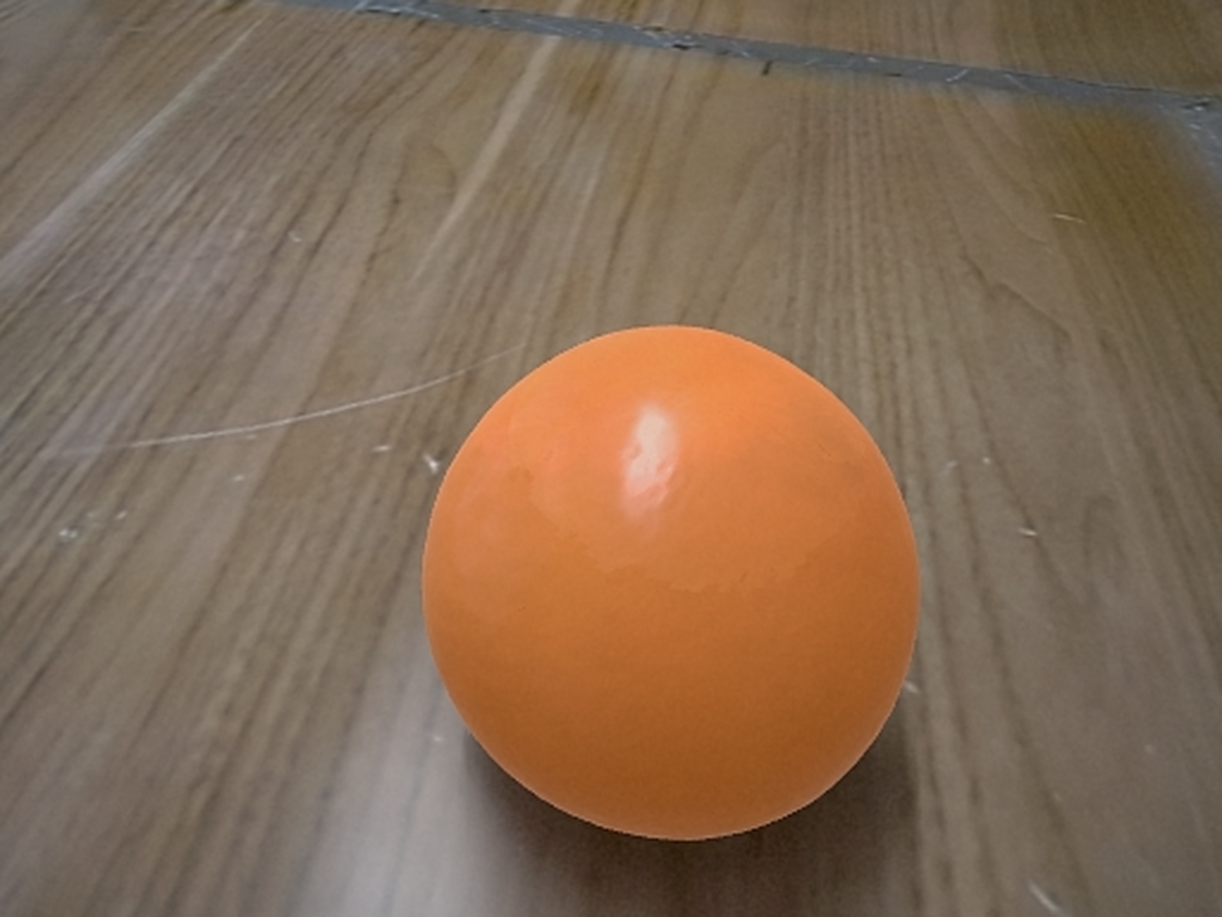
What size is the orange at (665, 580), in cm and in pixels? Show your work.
Actual size ≈ 6.9 cm
Opposite edges: (463, 445), (882, 725)
Apparent size = √((882 − 463)² + (725 − 445)²) = 504 px
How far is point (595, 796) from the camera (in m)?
0.138
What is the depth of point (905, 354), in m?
0.270
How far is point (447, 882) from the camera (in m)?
0.164
